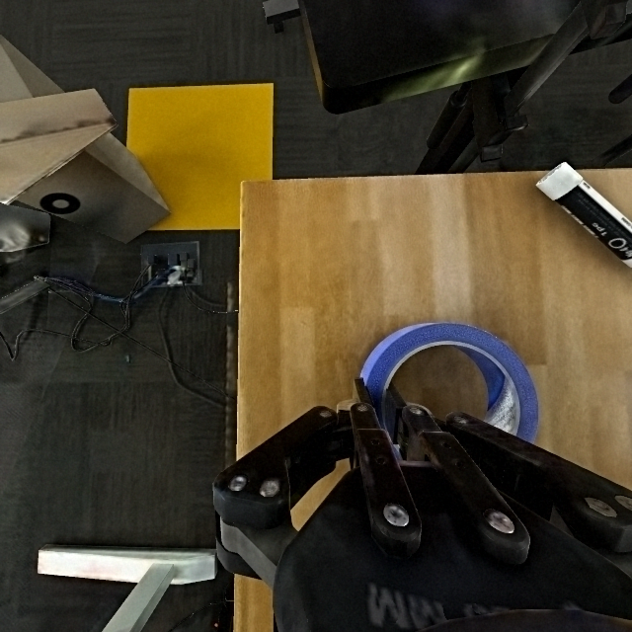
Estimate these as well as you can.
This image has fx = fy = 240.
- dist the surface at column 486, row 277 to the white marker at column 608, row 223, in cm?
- My estimate is 8.2 cm.
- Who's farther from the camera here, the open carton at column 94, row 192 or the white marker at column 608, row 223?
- The open carton is further away.
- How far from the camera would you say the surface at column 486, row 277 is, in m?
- Maybe 0.181 m.
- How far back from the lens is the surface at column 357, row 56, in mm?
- Roughly 179 mm from the viewpoint.
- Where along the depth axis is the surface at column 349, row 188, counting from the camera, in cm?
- Looks like 18.8 cm.
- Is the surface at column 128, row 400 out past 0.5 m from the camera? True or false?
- True
